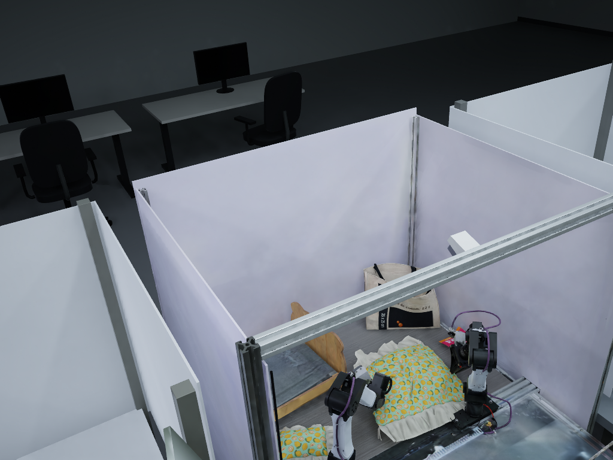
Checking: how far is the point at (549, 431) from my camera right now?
2.18 metres
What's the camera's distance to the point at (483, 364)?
1.99 metres
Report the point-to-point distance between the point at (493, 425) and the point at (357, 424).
0.52 metres
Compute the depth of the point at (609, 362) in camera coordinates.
2.06 metres
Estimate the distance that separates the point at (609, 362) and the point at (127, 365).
1.79 metres
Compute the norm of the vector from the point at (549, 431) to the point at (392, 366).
0.63 metres
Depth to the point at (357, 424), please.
2.26 metres
